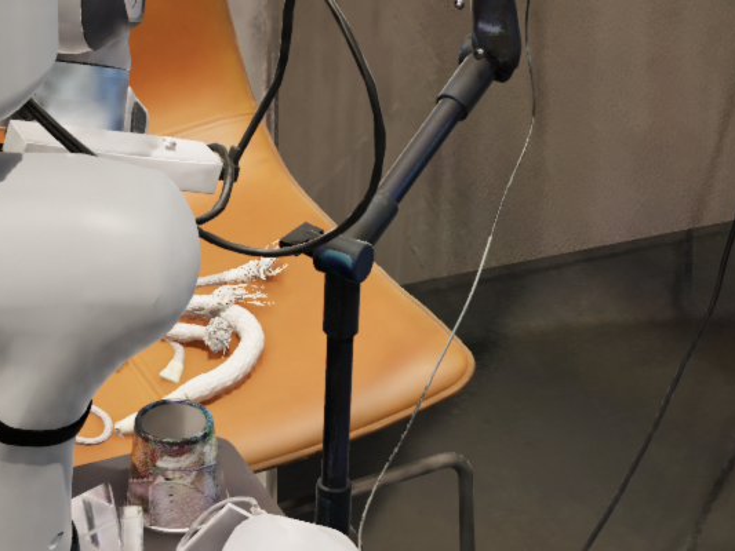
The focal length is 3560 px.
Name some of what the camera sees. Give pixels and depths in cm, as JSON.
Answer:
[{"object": "white rope", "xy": [218, 329], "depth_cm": 269.4}]

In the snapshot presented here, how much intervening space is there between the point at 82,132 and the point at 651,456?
1720 mm

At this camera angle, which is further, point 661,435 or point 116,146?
point 661,435

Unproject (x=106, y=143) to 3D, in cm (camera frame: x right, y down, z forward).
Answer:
(-16.2, -8.2, 221.0)

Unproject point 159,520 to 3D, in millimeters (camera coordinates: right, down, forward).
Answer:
(-140, 165, 2397)

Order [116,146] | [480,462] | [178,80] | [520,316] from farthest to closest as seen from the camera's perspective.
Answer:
[520,316] → [480,462] → [178,80] → [116,146]

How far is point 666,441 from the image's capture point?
3.866 m

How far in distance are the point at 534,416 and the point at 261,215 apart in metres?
1.104

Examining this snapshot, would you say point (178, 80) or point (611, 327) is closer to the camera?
point (178, 80)

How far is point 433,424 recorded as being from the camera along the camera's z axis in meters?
3.887

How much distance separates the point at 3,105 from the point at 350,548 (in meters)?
0.516

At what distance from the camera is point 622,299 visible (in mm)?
4112

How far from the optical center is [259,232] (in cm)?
283.3

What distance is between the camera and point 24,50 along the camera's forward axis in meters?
1.824

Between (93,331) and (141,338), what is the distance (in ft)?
0.095

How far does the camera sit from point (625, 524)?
373.4cm

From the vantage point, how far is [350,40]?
212.9 cm

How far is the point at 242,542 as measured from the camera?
2221 millimetres
